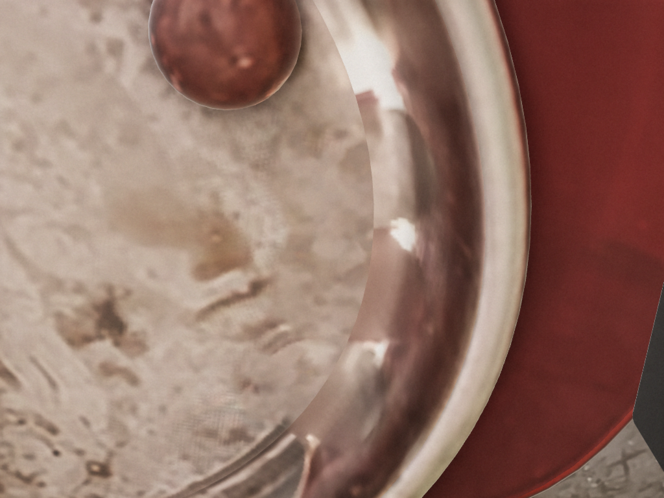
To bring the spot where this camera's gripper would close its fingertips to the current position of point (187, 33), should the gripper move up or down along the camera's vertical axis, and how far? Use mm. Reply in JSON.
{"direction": "up", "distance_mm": 45}

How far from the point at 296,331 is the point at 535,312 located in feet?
0.206

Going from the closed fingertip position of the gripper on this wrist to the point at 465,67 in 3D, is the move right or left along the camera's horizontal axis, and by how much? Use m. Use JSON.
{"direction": "right", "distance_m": 0.027}

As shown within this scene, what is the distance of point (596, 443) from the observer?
0.751ft

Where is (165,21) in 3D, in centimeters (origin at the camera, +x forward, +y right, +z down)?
(15.3, -3.2, -4.4)

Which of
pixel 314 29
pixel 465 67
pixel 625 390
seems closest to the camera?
pixel 465 67

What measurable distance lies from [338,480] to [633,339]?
0.088m

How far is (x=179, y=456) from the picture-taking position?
22.8 centimetres

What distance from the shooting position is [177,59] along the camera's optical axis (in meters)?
0.153

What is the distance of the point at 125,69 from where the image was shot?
178mm

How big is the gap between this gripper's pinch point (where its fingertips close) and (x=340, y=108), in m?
0.107

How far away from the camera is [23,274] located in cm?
20.1

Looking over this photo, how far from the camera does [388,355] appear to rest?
0.681 feet

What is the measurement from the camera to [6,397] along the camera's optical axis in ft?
0.718

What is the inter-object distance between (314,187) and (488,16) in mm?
62

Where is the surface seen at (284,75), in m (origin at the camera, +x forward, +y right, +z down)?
(0.163, -0.010, -0.036)

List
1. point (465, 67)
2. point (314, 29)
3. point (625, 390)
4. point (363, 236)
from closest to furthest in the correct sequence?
point (465, 67) → point (314, 29) → point (363, 236) → point (625, 390)

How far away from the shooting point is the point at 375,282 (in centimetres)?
20.3

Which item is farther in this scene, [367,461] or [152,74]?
[367,461]

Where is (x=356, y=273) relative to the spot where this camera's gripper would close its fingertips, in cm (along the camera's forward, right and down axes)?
(11.9, 0.8, 0.2)

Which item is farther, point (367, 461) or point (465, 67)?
point (367, 461)

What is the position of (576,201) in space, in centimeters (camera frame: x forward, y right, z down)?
(19.5, 6.0, -1.2)

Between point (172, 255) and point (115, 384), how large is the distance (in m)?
0.044

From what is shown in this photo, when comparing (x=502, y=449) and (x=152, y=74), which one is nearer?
(x=152, y=74)

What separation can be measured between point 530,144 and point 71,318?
12.4 centimetres

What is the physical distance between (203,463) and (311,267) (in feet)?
0.235

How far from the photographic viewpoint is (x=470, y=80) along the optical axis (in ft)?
0.496
